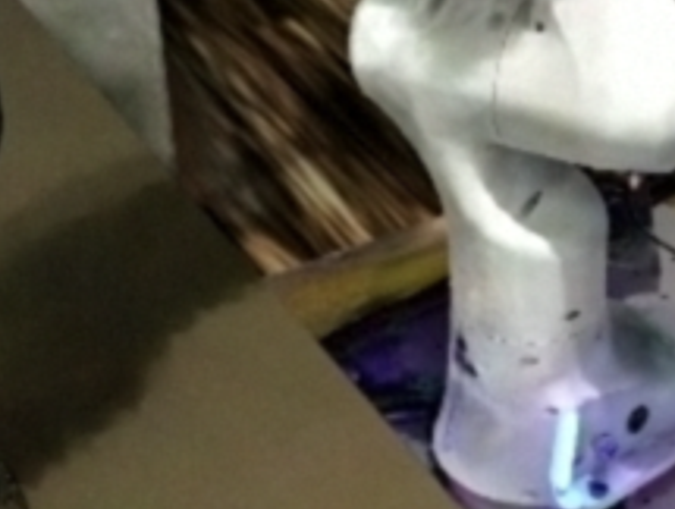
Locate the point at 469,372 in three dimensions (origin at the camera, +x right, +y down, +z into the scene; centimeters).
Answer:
(9.5, 8.5, 137.3)

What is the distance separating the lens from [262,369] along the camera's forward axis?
4.304 ft

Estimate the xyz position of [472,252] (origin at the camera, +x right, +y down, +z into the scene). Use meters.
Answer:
(0.093, -0.001, 1.306)

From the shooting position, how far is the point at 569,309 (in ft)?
4.329

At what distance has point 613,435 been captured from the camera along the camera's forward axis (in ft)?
4.604

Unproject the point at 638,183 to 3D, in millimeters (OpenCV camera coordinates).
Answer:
(246, -58, 1558)

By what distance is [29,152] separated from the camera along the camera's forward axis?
155.9 cm

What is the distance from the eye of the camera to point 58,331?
1359mm

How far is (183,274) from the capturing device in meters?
1.407

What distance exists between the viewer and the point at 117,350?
1337 millimetres

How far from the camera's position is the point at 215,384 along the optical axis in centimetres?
130.1

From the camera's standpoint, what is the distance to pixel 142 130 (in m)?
2.771
